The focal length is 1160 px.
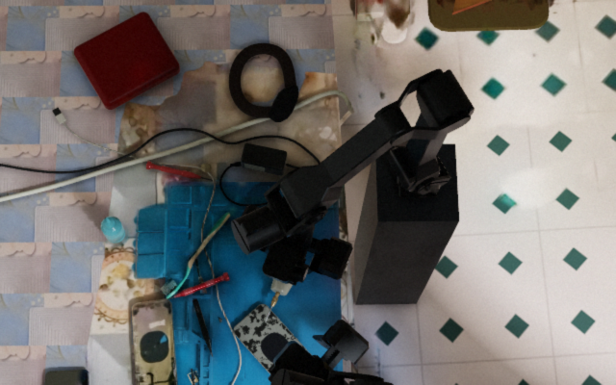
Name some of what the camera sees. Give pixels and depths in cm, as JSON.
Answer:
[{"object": "dark red case", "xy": [110, 66], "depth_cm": 202.2}, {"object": "blue work mat", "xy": [185, 228], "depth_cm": 197.4}, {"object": "thick white cable", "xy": [208, 138], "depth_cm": 201.5}, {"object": "gold phone back housing", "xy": [148, 314], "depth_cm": 192.7}]

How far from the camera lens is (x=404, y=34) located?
9.410 ft

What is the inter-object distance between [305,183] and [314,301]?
1.052 ft

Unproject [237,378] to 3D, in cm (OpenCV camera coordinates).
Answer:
(-11.6, 30.5, 190.3)

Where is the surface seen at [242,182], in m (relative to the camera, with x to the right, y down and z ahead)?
(-0.113, -0.017, 1.996)

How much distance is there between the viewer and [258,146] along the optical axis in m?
1.981

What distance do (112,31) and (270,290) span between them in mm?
538

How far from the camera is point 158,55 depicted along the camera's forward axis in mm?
2030

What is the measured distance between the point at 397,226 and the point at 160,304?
42.9 centimetres

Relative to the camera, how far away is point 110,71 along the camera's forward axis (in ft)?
6.626

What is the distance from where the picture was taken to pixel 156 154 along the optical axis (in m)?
2.004

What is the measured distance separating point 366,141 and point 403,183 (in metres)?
0.255

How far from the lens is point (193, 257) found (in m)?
1.941

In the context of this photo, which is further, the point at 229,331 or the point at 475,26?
the point at 475,26

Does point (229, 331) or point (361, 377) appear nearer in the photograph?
point (361, 377)

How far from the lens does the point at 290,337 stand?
191.4 cm

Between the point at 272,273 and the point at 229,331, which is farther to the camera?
the point at 229,331

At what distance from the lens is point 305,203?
5.537 feet
